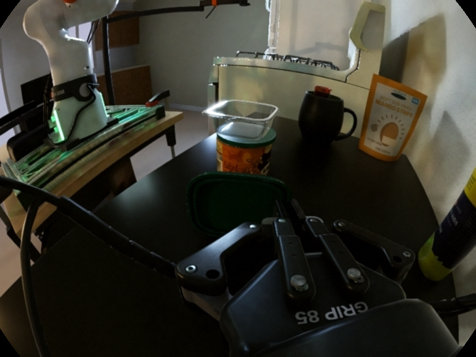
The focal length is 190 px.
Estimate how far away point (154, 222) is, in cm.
21.5
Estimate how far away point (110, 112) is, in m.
0.564
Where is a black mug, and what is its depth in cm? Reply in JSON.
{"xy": [315, 124], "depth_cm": 37.1}
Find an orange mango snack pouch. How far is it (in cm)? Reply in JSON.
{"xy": [382, 132], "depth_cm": 35.3}
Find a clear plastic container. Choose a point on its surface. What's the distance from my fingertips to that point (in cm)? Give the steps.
Where the fingertips would meet: pixel (284, 209), depth ≈ 16.2 cm
Clear plastic container: pixel (229, 116), depth ≈ 22.7 cm
Ahead = object depth − fingertip depth = 22.7 − 16.2 = 6.5 cm
Right of the fingertips ≈ -5.0 cm
Down from the fingertips ≈ -10.2 cm
Total distance = √(ahead² + right² + down²) = √(6.5² + (-5.0)² + (-10.2)²) = 13.1 cm
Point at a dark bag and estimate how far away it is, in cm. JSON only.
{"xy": [28, 145], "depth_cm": 31.6}
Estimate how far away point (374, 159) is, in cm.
37.2
